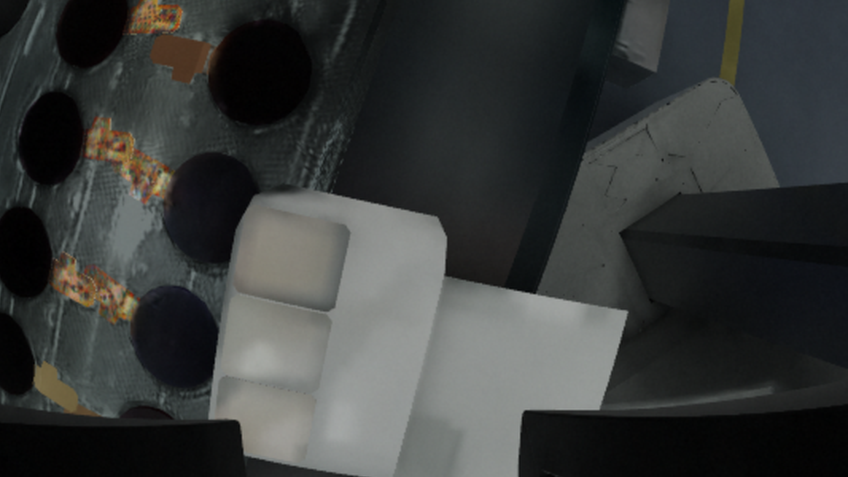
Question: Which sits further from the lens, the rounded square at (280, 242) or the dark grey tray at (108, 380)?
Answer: dark grey tray

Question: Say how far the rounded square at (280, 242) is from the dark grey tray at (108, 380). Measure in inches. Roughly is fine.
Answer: 4

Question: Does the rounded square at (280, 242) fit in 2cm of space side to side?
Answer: Nope

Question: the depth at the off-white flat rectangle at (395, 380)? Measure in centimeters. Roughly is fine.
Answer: 15

